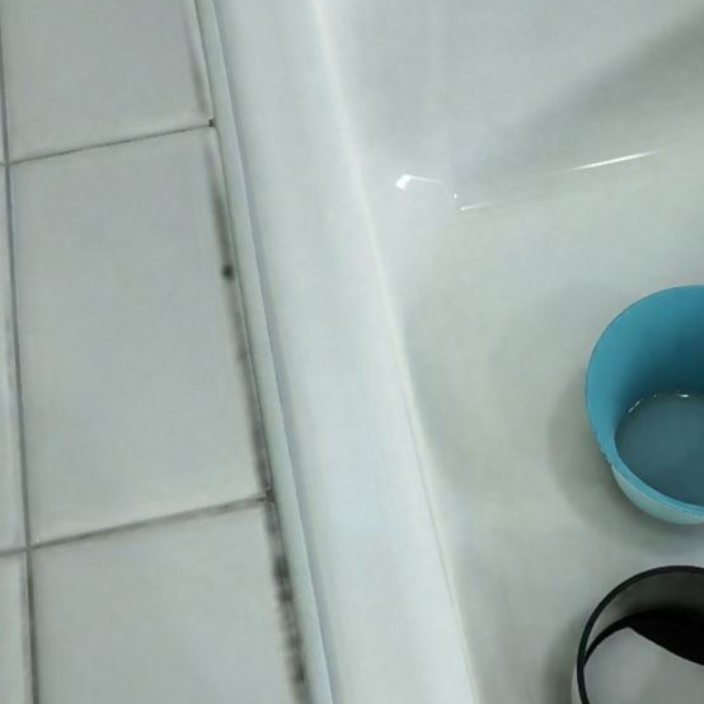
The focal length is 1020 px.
**Which of these two is further from the camera: the spot at (103, 467), the spot at (17, 178)?**
The spot at (17, 178).

**Which of these two is further from the camera: the spot at (671, 601), the spot at (136, 186)?**
The spot at (671, 601).

**Which of these two is further from the camera: the spot at (196, 103), the spot at (134, 445)?**
The spot at (196, 103).

